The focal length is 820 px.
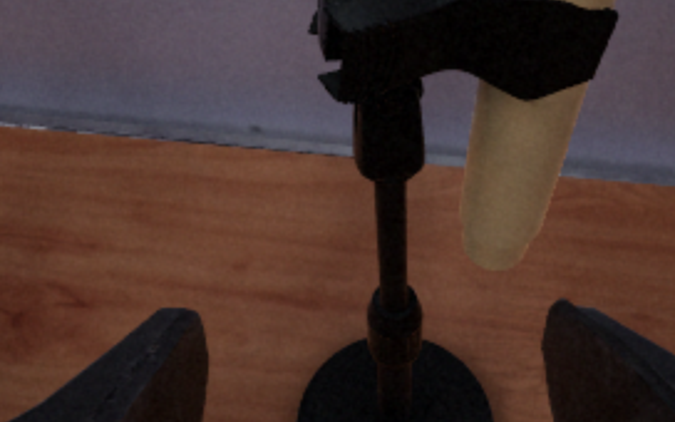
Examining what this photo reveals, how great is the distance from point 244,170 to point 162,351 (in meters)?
0.495

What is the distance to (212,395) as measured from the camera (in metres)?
0.489

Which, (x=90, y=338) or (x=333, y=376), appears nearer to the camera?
(x=333, y=376)

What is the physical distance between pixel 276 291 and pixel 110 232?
0.127m

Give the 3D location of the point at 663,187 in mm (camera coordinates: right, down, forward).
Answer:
(222, -16, 557)

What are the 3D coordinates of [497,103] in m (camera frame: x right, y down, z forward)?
(0.048, -0.033, 0.244)

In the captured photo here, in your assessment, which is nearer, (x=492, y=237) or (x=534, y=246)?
(x=492, y=237)

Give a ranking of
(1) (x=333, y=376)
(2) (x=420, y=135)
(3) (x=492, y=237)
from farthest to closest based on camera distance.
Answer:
(1) (x=333, y=376) > (3) (x=492, y=237) > (2) (x=420, y=135)

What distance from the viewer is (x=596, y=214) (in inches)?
21.55

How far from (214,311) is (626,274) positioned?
26.1cm

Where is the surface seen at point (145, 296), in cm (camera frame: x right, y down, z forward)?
(-12.4, 5.5, 53.1)

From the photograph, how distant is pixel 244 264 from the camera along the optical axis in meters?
0.541

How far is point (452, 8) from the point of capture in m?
0.211

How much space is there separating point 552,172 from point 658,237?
0.302 metres

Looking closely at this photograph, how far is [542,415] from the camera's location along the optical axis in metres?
0.471

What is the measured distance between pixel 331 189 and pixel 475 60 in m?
0.348

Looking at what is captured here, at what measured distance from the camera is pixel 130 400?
81 millimetres

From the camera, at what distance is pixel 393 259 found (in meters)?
0.311

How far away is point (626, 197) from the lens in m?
0.554

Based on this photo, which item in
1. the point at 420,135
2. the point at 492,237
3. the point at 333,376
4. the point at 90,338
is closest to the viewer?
the point at 420,135

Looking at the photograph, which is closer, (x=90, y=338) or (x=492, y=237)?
(x=492, y=237)

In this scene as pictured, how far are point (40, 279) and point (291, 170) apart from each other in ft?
0.602

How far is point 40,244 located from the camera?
55.9 cm
